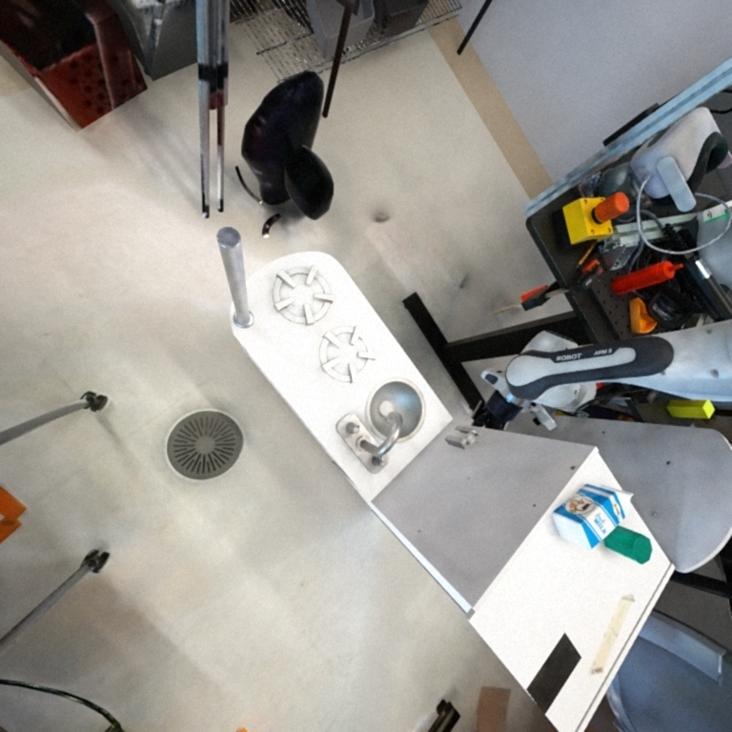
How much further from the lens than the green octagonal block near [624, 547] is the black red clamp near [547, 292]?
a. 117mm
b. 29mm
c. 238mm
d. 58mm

c. 238mm

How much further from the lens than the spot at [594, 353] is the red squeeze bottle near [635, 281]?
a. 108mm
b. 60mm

a. 108mm

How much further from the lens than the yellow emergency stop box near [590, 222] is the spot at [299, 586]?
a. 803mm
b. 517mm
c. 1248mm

b. 517mm

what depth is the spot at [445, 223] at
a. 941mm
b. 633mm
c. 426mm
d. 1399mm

d. 1399mm

